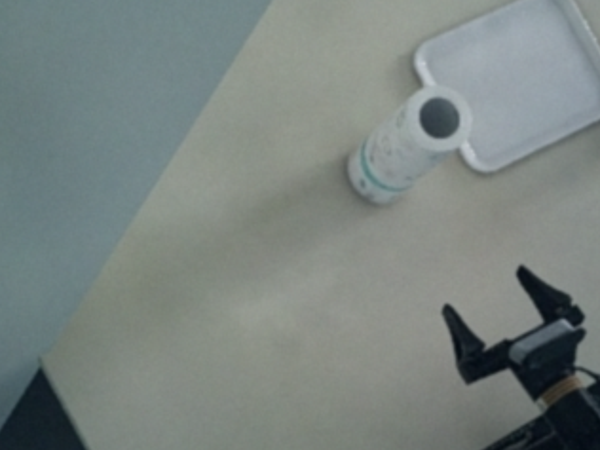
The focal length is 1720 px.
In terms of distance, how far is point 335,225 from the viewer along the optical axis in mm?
2199

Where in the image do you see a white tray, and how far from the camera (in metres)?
(523,97), 2.312 metres

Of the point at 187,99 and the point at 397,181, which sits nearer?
the point at 187,99

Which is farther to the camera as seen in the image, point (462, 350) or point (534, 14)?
point (534, 14)

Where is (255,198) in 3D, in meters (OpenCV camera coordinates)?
(-0.056, -0.034, 2.181)

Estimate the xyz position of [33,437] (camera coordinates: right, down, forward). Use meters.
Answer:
(-0.428, 0.341, 2.781)

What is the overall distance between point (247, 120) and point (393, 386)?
386 millimetres

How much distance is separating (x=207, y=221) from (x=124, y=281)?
5.23 inches

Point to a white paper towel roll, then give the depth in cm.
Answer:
(445, 122), 204.9 cm

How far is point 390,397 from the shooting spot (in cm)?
215.8

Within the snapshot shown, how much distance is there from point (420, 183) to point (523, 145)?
15.6cm

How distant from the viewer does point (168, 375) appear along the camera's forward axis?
6.869 ft

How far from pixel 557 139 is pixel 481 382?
1.150 ft

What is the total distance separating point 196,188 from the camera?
7.099 feet

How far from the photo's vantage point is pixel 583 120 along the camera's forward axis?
2.318m

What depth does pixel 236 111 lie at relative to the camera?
2205mm

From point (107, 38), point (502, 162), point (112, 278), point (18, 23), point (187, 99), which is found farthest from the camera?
point (502, 162)

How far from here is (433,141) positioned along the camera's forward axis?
1.991m

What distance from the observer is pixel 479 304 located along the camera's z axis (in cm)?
222.1
